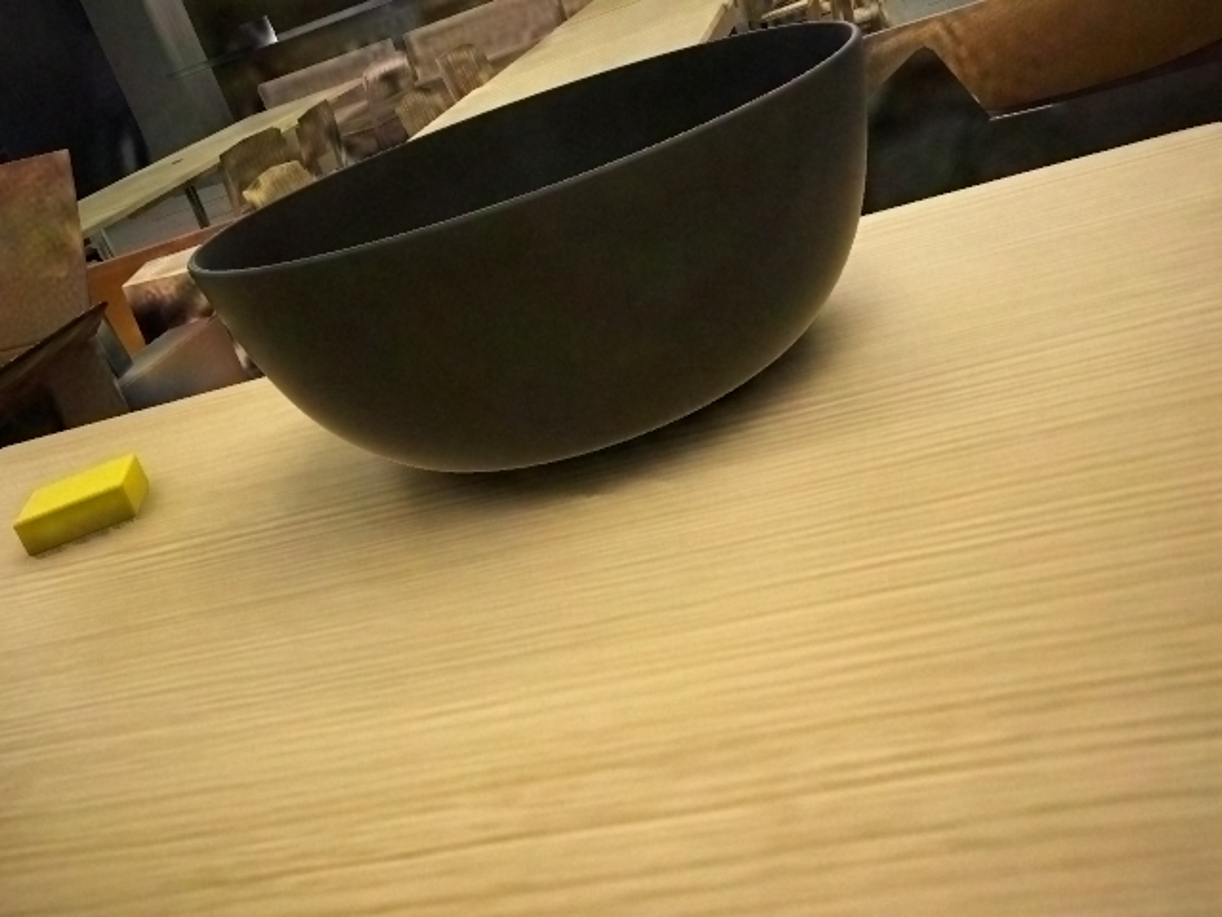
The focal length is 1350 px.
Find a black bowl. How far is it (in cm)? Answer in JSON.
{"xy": [730, 193], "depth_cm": 26.6}
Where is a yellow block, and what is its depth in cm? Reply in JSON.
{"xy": [84, 491], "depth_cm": 38.2}
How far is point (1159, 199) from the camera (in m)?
0.343
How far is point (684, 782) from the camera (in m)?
0.187
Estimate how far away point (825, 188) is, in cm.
28.7
